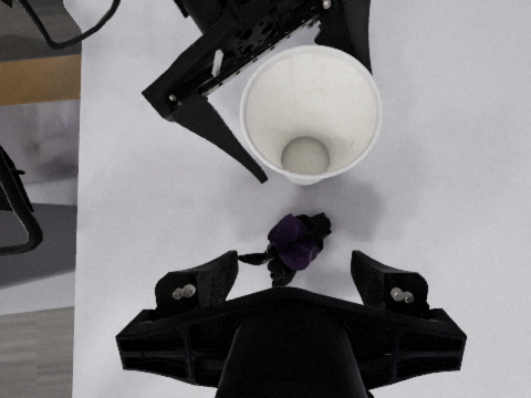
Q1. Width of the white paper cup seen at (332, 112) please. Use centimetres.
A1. 8.7 centimetres.

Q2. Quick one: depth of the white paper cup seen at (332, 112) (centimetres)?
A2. 18.4 centimetres.

